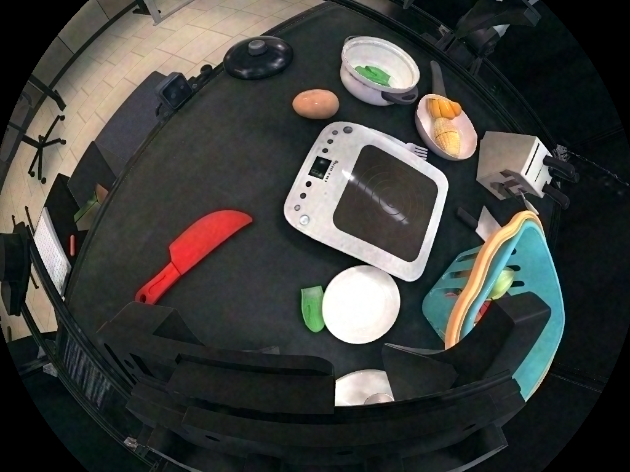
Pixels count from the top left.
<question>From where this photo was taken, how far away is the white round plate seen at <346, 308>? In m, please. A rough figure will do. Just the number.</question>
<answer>0.26</answer>
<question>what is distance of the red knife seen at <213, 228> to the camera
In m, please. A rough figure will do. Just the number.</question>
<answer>0.25</answer>
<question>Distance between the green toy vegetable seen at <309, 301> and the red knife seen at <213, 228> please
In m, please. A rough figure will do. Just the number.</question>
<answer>0.14</answer>
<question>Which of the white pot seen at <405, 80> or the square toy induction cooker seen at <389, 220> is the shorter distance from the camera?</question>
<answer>square toy induction cooker</answer>
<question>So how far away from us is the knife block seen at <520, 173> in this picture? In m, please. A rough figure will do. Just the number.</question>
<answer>0.20</answer>
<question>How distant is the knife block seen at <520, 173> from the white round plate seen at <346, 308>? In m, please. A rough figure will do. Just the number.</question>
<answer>0.30</answer>
